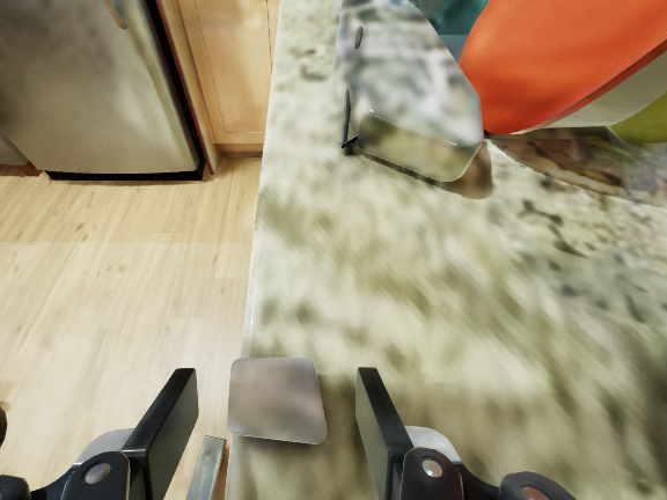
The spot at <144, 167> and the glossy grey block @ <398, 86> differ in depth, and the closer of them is the glossy grey block @ <398, 86>.
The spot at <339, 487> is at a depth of 107 millimetres.
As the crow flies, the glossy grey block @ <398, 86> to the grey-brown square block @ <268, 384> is 209 millimetres.
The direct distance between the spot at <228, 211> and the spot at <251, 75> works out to 565 millimetres.
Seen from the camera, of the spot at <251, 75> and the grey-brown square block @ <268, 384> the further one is the spot at <251, 75>.
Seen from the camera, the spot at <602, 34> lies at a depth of 183 millimetres.
